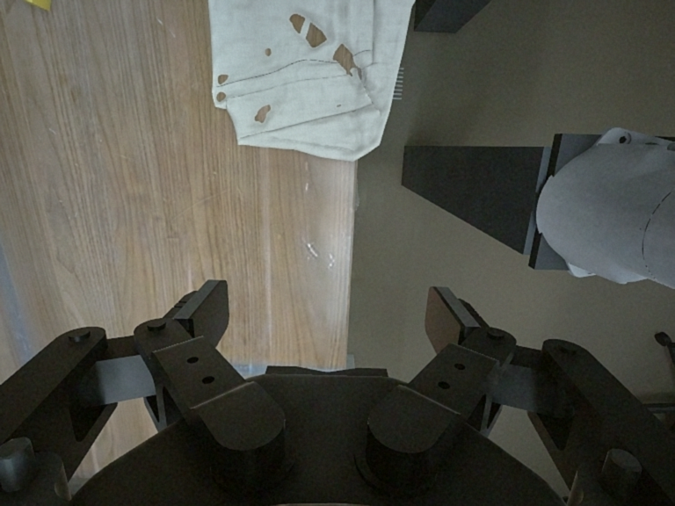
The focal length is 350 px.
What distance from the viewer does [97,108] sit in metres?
0.41

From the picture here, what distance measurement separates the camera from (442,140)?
125.2cm

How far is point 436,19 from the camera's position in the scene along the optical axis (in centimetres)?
103.5

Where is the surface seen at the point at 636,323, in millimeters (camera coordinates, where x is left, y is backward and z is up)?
(-1279, -1486, -302)

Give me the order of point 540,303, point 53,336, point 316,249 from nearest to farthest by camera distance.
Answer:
point 316,249
point 53,336
point 540,303

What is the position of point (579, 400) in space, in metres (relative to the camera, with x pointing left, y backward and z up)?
(-0.057, -0.082, -0.035)

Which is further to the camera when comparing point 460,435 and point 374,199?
point 374,199

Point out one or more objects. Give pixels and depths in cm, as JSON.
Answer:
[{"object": "white cloth", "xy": [370, 29], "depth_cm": 37.9}]

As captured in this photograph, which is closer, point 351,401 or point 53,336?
point 351,401

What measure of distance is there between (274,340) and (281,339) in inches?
0.40

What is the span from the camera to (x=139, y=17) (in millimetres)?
379

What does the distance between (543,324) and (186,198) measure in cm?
153.8

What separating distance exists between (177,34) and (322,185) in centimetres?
22.9

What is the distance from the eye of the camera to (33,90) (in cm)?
39.9

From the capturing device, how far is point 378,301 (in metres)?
1.44

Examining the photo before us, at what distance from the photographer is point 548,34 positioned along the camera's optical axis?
1157 millimetres

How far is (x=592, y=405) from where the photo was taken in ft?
0.25

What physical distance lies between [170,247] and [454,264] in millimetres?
1165
